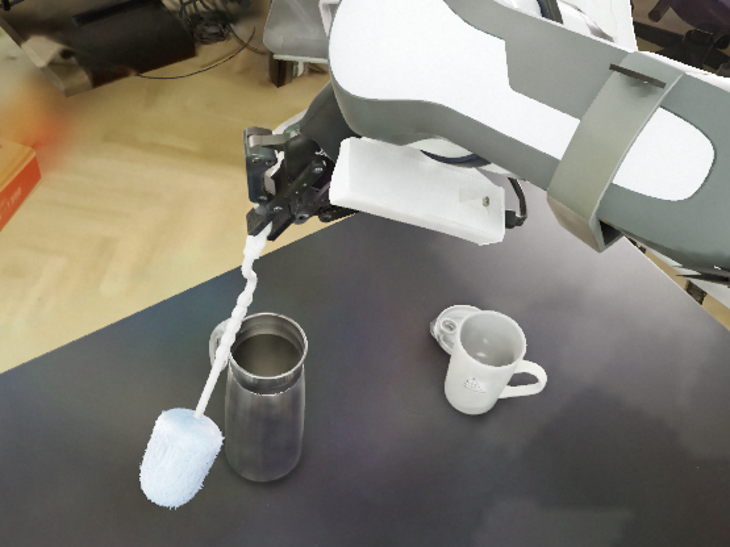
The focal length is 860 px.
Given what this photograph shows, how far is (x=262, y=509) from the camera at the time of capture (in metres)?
1.023

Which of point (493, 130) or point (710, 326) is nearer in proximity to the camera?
point (493, 130)

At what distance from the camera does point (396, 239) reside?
131.2 centimetres

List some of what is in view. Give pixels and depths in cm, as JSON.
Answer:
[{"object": "white mug", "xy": [487, 374], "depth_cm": 104.6}, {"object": "silver metal container", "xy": [271, 381], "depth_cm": 87.8}]

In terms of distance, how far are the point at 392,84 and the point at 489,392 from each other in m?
0.742

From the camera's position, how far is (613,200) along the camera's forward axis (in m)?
0.319

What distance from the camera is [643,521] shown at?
1071 mm

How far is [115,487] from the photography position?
1019mm

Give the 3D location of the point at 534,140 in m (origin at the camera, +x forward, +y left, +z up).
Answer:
(0.343, -0.066, 0.052)

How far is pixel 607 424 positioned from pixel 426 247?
1.179 feet

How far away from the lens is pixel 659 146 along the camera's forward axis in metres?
0.307

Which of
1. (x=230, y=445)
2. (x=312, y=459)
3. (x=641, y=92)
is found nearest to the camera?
(x=641, y=92)

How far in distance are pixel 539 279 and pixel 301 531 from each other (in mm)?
524

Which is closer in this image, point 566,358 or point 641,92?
point 641,92

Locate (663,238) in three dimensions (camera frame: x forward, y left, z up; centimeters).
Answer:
(30.7, -10.3, 1.2)

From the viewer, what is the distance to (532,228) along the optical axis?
1.357m

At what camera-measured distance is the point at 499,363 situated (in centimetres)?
113.6

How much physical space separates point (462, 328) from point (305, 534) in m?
0.311
